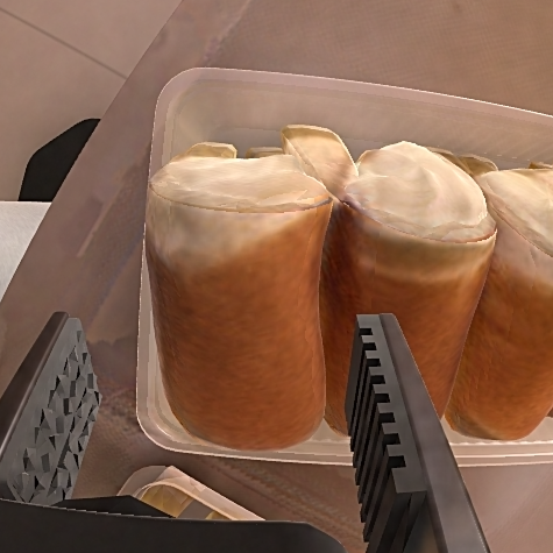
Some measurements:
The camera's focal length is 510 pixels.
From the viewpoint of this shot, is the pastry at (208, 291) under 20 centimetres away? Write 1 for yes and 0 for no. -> 1
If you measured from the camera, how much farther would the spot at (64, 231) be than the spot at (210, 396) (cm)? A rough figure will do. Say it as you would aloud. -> Four centimetres
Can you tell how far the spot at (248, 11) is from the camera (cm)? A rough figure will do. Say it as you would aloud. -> Eighteen centimetres
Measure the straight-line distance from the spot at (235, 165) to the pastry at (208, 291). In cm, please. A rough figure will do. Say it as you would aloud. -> Four centimetres
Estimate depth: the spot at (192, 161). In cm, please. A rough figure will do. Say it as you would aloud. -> Sixteen centimetres
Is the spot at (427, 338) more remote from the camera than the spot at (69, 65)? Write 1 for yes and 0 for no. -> 0
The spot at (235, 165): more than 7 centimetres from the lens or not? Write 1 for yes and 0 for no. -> 1
